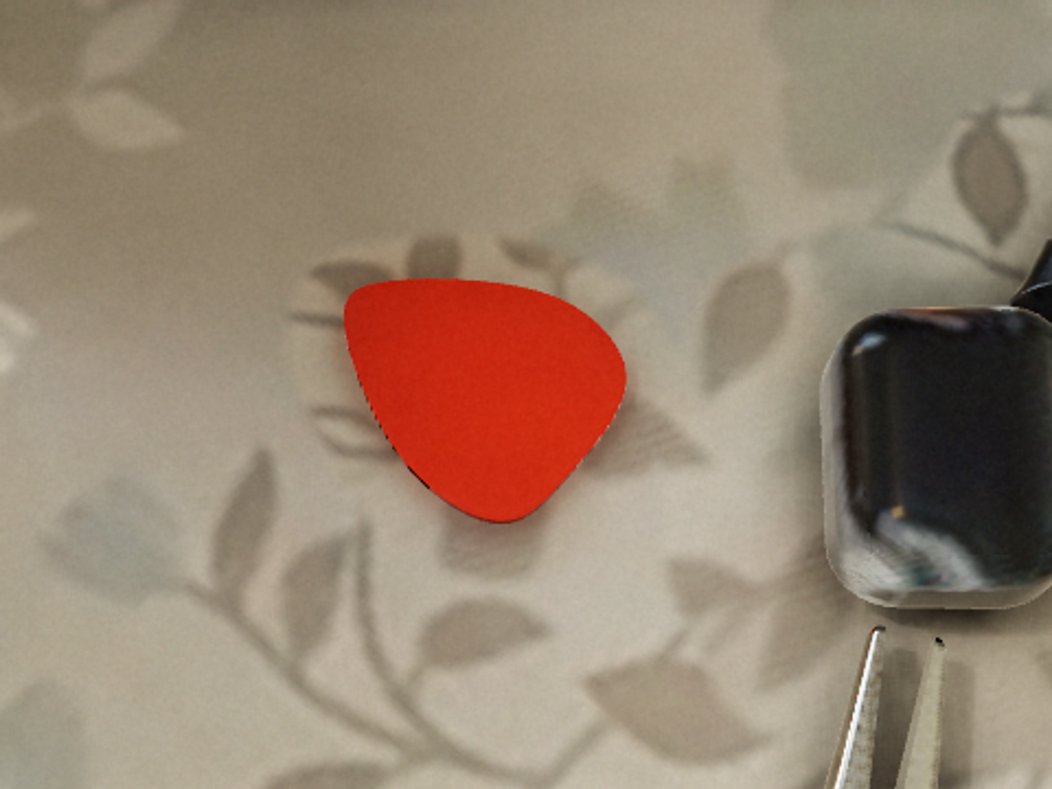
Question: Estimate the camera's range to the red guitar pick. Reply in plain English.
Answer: The red guitar pick sits 233 mm from the camera.

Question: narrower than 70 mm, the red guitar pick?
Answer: Yes

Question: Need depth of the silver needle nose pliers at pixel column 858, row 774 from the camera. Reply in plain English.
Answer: The silver needle nose pliers at pixel column 858, row 774 lies at roughly 215 mm from the camera.

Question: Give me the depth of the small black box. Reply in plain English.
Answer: Seen from the camera, the small black box lies at a depth of 216 mm.

